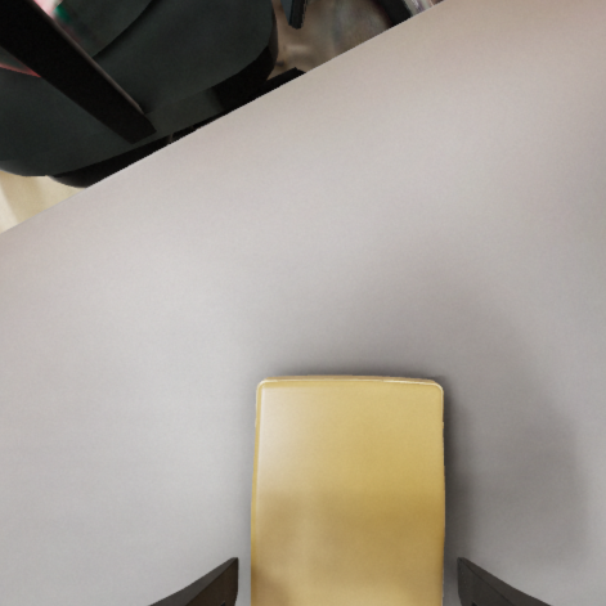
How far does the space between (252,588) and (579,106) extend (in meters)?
0.261

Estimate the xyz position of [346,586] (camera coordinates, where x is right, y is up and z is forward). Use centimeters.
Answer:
(1.9, -11.2, 13.0)

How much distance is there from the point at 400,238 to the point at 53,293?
0.544ft

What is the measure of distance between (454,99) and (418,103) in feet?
0.058

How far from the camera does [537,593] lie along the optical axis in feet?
0.447

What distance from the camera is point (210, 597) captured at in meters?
0.112

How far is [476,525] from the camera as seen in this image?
141 mm

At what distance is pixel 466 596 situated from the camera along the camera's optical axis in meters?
0.117

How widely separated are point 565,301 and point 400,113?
12.0 centimetres

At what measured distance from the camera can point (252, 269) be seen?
0.521 ft

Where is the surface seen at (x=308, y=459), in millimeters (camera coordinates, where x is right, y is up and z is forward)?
(4, -63, 134)

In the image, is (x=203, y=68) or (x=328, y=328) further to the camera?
(x=203, y=68)

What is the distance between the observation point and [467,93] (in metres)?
0.149

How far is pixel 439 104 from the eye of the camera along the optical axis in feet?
0.494

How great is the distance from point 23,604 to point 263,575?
0.377 ft

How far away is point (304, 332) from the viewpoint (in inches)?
6.08

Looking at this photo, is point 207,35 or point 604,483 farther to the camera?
point 207,35

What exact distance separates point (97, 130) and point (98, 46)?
0.345 ft

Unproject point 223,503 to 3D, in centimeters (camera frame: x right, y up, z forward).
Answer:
(-3.4, -9.1, 15.6)

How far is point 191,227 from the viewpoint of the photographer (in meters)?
0.163

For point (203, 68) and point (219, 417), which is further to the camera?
point (203, 68)
